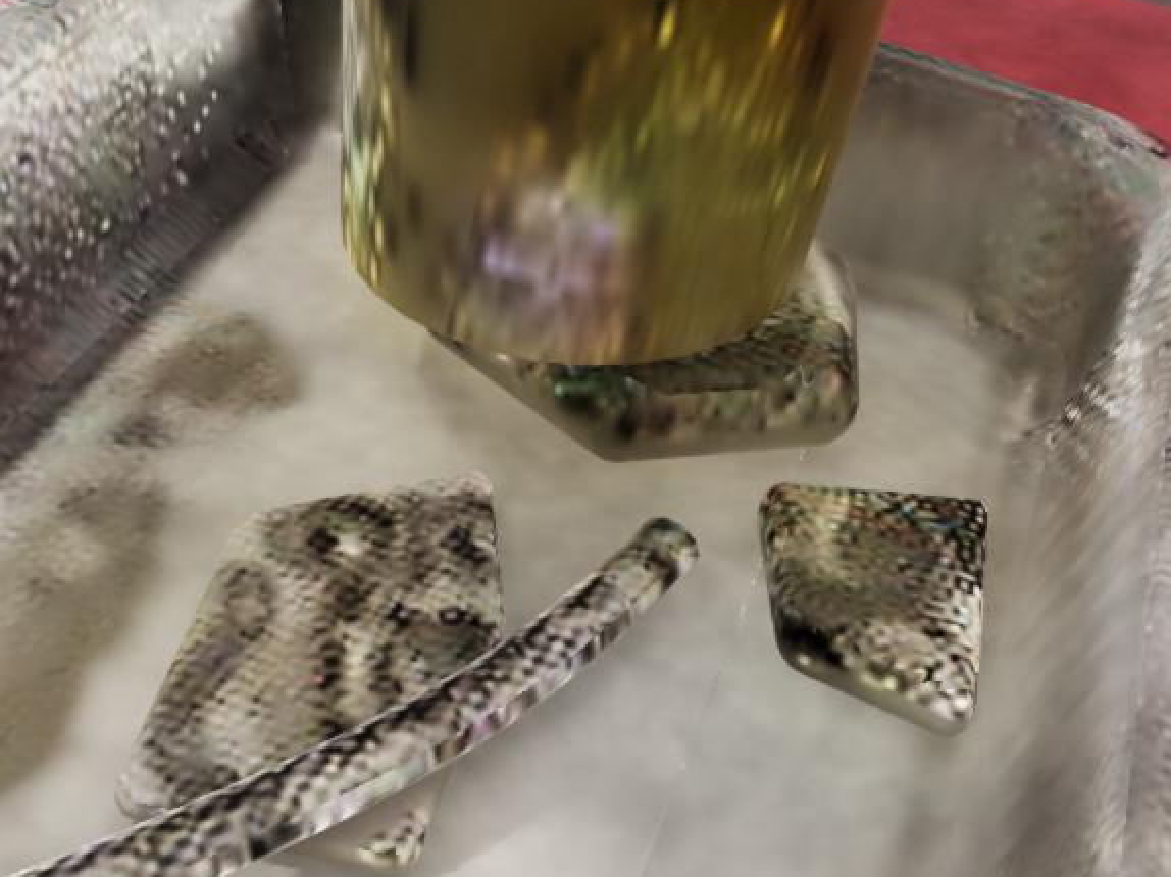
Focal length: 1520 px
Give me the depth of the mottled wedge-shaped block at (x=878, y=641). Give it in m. roughly 0.219 m
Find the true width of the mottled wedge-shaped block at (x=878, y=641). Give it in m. roughly 0.032 m
